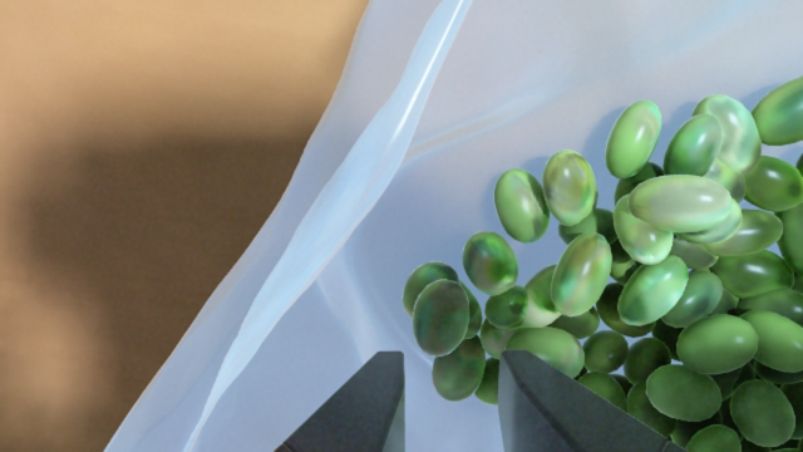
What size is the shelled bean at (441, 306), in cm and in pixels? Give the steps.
Real size ≈ 1.5 cm
Edges: (441, 278), (441, 356)
Size in pixels = 356 − 278 = 78 px
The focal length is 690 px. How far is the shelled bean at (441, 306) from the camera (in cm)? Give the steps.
Distance from the camera = focal length × real size / size in pixels = 690 × 1.5 / 78 = 13.3 cm
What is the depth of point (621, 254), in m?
0.125
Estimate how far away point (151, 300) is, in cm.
15.0
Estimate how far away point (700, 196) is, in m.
0.106
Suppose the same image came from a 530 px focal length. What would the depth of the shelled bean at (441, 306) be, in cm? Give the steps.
Distance from the camera = focal length × real size / size in pixels = 530 × 1.5 / 78 = 10.2 cm
